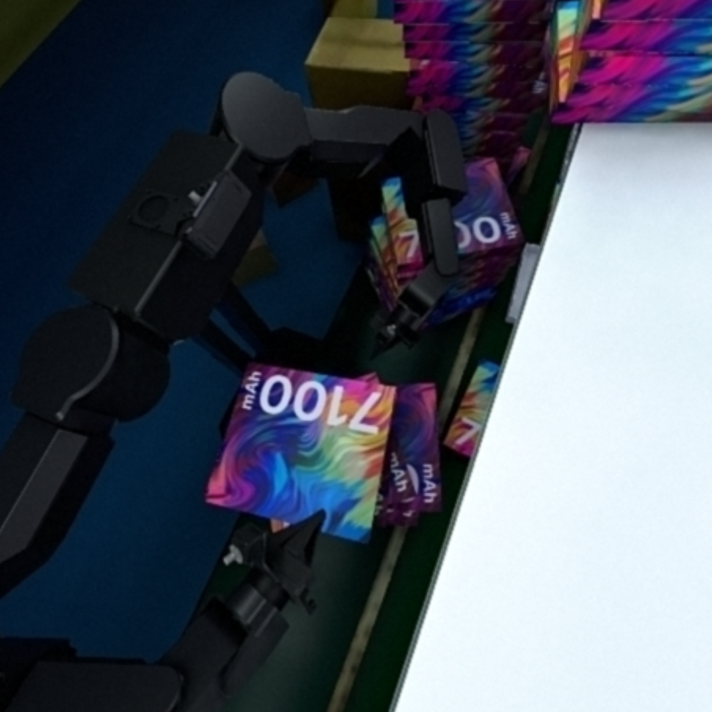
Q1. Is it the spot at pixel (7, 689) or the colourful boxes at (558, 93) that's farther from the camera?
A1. colourful boxes at (558, 93)

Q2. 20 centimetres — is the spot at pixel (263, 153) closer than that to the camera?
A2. no

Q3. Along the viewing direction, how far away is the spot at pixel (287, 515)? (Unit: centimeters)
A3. 55.7

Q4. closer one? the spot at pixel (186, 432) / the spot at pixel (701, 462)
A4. spot at pixel (701, 462)

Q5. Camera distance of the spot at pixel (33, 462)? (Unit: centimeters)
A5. 34.0

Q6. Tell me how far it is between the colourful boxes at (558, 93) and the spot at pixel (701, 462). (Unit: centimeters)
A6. 59.6

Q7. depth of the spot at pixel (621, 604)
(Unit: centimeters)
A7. 38.8

